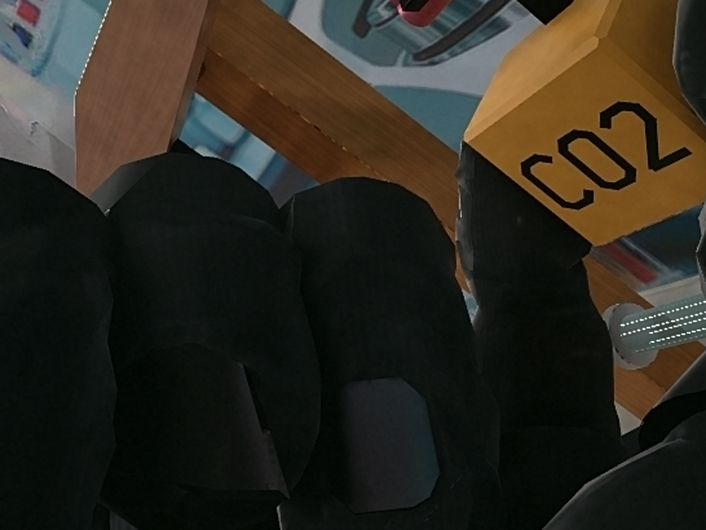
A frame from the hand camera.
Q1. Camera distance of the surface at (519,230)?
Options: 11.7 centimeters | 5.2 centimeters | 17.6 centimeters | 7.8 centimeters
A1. 11.7 centimeters

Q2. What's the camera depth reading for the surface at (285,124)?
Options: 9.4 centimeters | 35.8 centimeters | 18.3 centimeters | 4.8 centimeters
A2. 18.3 centimeters

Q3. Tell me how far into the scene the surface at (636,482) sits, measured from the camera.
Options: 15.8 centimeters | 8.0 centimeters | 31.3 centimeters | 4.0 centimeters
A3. 4.0 centimeters

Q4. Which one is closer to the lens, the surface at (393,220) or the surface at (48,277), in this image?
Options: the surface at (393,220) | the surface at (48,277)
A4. the surface at (48,277)

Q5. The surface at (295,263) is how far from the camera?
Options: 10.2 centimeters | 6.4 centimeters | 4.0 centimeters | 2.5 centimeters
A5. 6.4 centimeters

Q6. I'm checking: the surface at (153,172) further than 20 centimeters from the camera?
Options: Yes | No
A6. No

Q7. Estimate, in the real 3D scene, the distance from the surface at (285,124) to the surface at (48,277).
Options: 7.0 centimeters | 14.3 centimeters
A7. 14.3 centimeters

